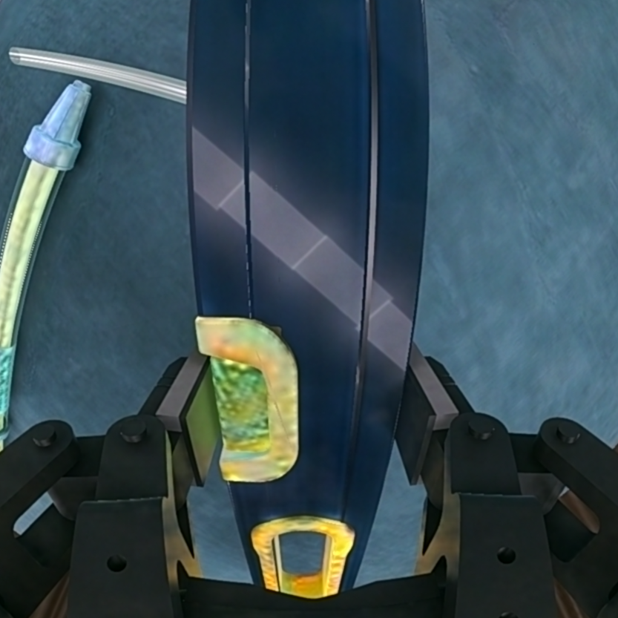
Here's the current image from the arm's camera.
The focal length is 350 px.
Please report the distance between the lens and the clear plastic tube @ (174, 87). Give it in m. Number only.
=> 0.131
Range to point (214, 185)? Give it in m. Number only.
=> 0.061
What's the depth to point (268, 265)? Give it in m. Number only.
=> 0.068
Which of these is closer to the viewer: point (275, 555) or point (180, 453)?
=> point (180, 453)
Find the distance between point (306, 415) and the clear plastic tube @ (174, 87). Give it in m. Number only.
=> 0.153
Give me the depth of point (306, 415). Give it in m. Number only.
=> 0.084
